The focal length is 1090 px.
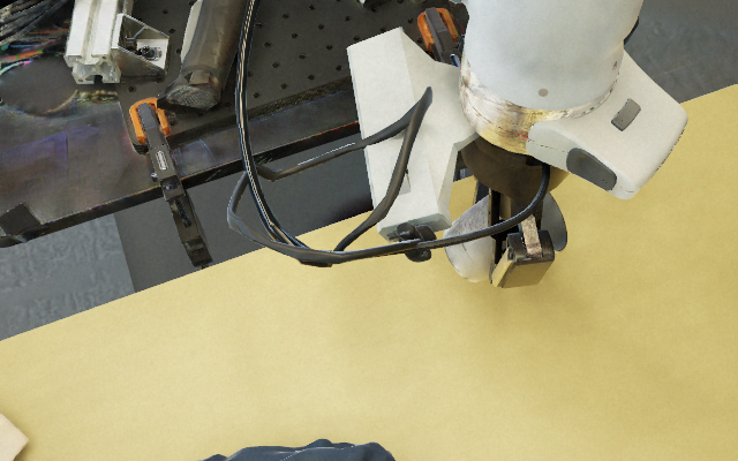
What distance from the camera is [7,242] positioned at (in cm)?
92.1

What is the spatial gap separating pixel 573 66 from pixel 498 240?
196 millimetres

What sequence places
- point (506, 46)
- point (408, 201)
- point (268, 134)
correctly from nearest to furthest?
point (506, 46) < point (408, 201) < point (268, 134)

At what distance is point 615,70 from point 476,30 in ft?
0.257

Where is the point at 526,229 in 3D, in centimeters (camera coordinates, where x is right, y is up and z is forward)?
(10.0, 0.0, 68.7)

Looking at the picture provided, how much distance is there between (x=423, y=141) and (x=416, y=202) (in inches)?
1.53

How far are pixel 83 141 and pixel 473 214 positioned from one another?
37.7cm

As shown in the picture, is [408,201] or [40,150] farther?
[40,150]

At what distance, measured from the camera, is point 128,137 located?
95.3 cm

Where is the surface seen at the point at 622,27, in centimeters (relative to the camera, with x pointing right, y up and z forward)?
(12.6, 10.1, 54.1)

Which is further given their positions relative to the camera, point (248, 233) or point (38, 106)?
point (38, 106)

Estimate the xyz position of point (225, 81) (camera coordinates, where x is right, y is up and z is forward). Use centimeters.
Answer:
(-12.4, 12.9, 93.9)

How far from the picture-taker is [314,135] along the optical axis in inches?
36.90

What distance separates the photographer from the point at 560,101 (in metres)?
0.580

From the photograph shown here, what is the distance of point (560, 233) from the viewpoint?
79.1cm

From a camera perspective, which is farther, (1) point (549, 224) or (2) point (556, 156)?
(1) point (549, 224)

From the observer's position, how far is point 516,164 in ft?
2.118

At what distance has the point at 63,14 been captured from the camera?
1.032 metres

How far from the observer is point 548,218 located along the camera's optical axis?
2.628 ft

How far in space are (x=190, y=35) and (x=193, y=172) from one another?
12.2 cm

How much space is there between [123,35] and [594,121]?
0.505m

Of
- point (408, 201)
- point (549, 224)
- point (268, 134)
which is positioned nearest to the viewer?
point (408, 201)

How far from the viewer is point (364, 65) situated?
66.1 centimetres
